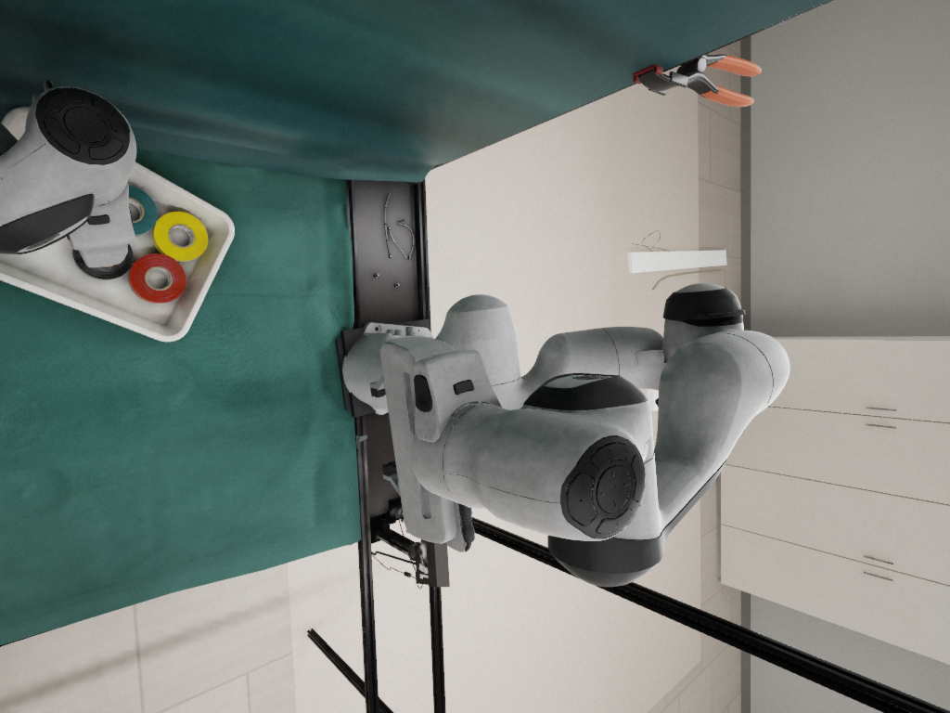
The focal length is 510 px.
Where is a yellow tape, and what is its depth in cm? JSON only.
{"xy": [186, 253], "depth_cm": 80.1}
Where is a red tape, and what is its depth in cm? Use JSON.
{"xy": [134, 273], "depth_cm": 75.8}
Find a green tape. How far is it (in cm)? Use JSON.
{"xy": [148, 208], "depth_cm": 76.7}
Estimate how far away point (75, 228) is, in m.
0.536
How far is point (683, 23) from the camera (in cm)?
56.3
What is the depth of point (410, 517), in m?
0.512
